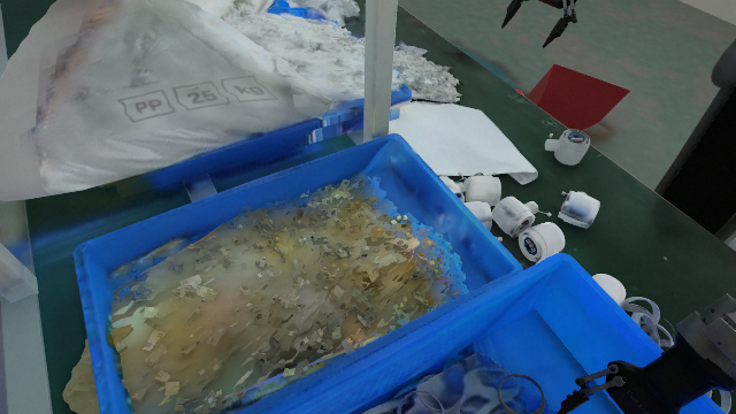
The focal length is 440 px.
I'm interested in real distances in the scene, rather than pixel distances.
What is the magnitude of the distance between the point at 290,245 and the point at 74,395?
0.351 metres

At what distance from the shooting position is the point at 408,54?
3.729 ft

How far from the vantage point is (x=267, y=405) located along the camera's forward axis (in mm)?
533

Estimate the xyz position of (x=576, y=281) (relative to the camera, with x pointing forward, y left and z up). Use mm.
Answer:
(607, -287, -102)

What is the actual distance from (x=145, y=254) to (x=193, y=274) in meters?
0.118

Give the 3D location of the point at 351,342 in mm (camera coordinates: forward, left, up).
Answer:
(640, 24, -196)

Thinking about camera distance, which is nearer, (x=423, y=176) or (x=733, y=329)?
(x=733, y=329)

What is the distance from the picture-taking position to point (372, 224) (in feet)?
2.576

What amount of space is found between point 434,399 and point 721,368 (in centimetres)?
31.6

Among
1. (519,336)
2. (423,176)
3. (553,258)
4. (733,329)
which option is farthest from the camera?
(423,176)

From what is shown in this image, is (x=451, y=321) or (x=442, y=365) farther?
(x=442, y=365)

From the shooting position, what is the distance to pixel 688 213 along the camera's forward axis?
115.8cm

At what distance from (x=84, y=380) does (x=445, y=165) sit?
0.710m

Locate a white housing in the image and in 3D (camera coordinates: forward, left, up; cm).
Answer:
(510, 220), at (77.3, -24.9, -2.3)

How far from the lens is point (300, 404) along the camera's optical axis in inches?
19.28

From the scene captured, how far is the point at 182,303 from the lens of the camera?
0.654 meters

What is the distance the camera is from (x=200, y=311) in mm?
642

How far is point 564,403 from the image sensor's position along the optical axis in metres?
0.540
